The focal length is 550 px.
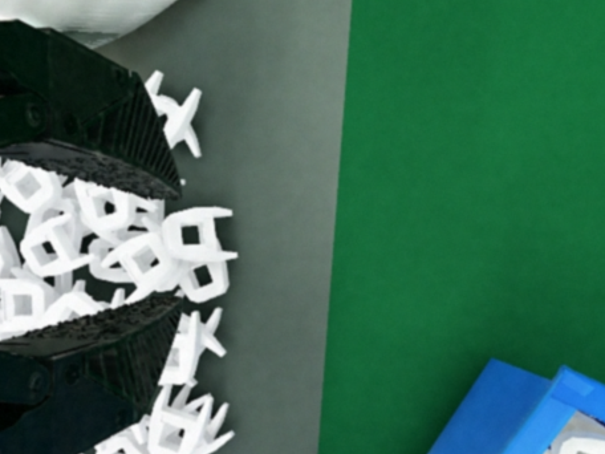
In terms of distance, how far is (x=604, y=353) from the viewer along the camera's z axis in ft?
0.70

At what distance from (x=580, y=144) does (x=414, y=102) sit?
0.234 ft

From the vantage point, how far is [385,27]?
9.42 inches

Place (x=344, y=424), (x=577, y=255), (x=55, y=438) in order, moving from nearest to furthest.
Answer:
1. (x=55, y=438)
2. (x=577, y=255)
3. (x=344, y=424)

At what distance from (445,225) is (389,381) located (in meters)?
0.07

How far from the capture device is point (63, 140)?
0.427 feet

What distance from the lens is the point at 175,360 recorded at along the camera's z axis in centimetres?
24.3

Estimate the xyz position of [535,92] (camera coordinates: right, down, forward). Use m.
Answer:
(0.097, -0.056, 0.223)

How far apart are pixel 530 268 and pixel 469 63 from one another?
9.1 cm

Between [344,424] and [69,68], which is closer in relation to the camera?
[69,68]

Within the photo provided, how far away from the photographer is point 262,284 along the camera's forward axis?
248 millimetres

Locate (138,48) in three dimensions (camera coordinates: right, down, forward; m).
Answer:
(-0.072, -0.080, 0.265)

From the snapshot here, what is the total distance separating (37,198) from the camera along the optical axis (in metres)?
0.25

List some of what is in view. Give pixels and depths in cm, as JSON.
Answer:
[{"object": "white bracket", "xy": [175, 235], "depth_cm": 23.2}]

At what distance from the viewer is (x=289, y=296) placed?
24.5cm

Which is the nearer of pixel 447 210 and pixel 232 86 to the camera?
pixel 447 210

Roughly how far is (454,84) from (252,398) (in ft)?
0.54

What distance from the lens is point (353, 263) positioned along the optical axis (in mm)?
239
